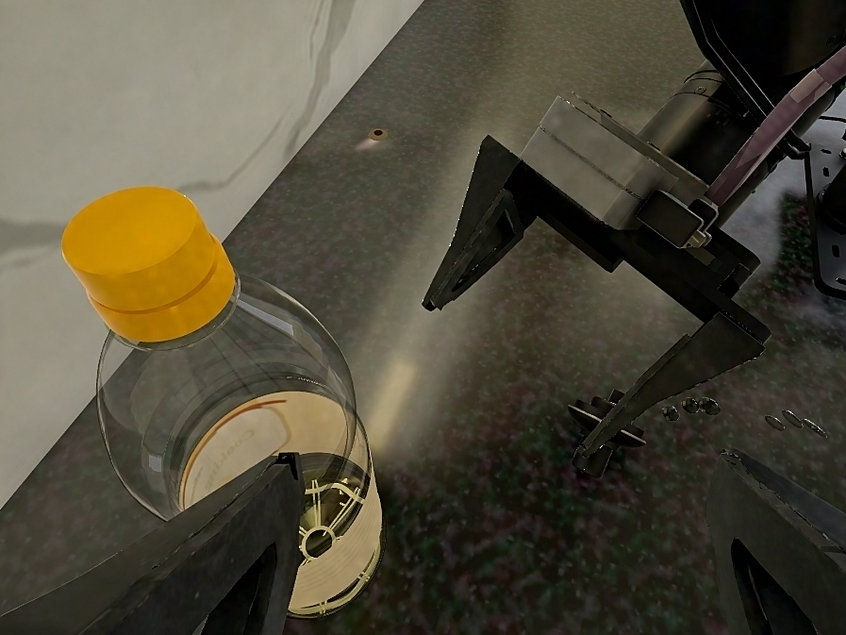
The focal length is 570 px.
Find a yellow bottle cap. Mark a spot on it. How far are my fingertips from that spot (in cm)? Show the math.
Where the fingertips would meet: at (501, 482), depth ≈ 9.7 cm
Yellow bottle cap: at (117, 231), depth ≈ 12.7 cm
Forward = object depth − fingertip depth = 12.7 − 9.7 = 3.0 cm
Right of the fingertips ≈ -8.5 cm
Down from the fingertips ≈ -4.5 cm
Straight-line distance = √(forward² + right² + down²) = √(3.0² + (-8.5)² + (-4.5)²) = 10.1 cm
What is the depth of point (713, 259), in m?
0.22
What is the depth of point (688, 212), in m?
0.17
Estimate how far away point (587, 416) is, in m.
0.36
